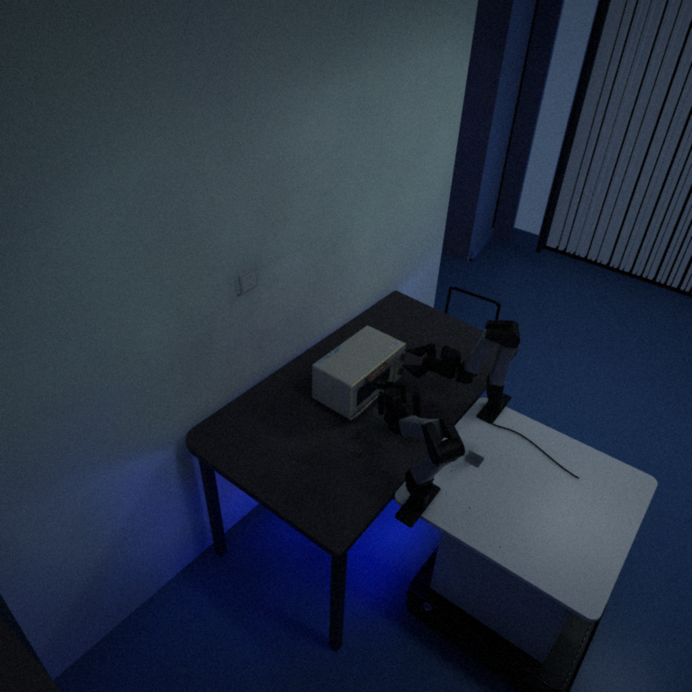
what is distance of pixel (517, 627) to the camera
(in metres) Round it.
2.2
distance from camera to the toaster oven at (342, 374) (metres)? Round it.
2.2
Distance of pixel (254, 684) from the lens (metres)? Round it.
2.2
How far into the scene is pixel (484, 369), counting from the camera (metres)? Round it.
2.6
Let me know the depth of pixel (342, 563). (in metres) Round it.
2.0
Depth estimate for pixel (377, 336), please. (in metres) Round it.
2.4
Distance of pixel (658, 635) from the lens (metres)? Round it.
2.4
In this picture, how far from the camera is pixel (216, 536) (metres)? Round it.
2.6
